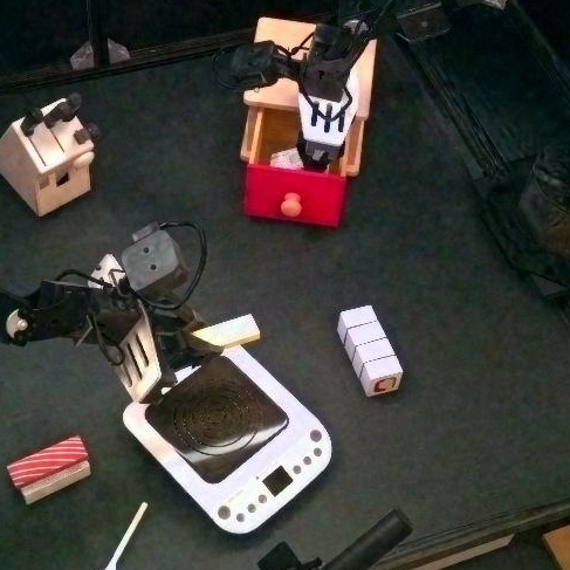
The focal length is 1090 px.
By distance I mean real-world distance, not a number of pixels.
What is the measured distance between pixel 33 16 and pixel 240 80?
0.346 metres

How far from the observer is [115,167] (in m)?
1.352

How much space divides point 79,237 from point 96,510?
346 millimetres

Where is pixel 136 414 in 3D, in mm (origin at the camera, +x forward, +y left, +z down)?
(1119, 152, 133)

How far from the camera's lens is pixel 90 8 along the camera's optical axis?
4.400 ft

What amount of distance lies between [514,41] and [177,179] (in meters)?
0.547

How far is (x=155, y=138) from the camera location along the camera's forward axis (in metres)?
1.385

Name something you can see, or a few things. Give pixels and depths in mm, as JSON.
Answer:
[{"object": "toy salmon slice", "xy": [18, 472], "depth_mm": 1074}, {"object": "white segmented block", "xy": [364, 336], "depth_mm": 1191}, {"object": "toy sushi", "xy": [48, 487], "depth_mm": 1085}, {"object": "toy omelette slice", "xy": [226, 338], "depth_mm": 1085}, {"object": "knife block", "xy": [49, 179], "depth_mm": 1251}]

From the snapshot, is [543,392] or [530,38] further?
[530,38]

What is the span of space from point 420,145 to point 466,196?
9.7cm

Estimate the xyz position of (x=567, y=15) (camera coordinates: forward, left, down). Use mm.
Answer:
(1513, -394, -376)

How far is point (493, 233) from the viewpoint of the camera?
130.0cm

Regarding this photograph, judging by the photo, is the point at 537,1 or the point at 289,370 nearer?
the point at 289,370

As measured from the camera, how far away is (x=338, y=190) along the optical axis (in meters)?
1.253

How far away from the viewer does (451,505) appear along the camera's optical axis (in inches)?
44.30

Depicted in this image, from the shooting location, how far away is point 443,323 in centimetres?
125.5

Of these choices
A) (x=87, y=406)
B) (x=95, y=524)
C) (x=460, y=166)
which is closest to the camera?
(x=95, y=524)

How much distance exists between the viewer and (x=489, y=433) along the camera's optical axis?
117.7cm
